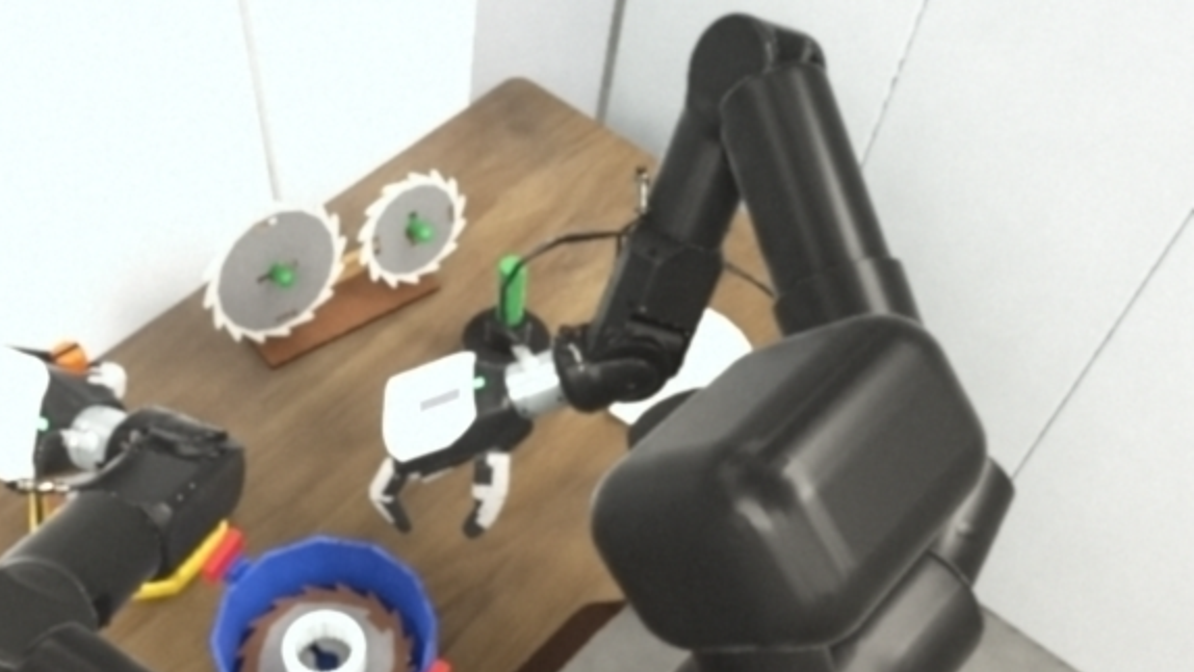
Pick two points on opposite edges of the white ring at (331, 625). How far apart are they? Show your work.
Actual span ≈ 6.7 cm
Opposite edges: (285, 659), (363, 650)
Span in the image = √((363 - 285)² + (659 - 650)²) = 79 px
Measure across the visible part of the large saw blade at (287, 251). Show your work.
Actual span ≈ 14.6 cm
Opposite edges: (227, 326), (322, 209)
Span in the image = √((322 - 227)² + (326 - 209)²) = 151 px
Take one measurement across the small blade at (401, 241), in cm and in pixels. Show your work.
Actual span ≈ 12.1 cm
Opposite edges: (374, 278), (444, 184)
Span in the image = √((444 - 374)² + (278 - 184)²) = 117 px
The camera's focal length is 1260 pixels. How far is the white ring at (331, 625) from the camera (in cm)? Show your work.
Distance from the camera = focal length × actual span / span in the image = 1260 × 6.7 / 79 = 106.9 cm
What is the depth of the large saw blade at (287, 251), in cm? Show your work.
Distance from the camera = focal length × actual span / span in the image = 1260 × 14.6 / 151 = 121.8 cm
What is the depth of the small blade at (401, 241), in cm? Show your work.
Distance from the camera = focal length × actual span / span in the image = 1260 × 12.1 / 117 = 130.3 cm
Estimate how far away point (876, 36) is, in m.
1.616
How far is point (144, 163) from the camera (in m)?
1.215
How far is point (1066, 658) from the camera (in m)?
2.046
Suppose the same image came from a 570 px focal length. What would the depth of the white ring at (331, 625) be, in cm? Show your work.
Distance from the camera = focal length × actual span / span in the image = 570 × 6.7 / 79 = 48.3 cm
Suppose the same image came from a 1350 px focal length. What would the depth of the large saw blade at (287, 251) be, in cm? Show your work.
Distance from the camera = focal length × actual span / span in the image = 1350 × 14.6 / 151 = 130.5 cm
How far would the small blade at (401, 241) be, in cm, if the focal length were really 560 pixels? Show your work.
Distance from the camera = focal length × actual span / span in the image = 560 × 12.1 / 117 = 57.9 cm
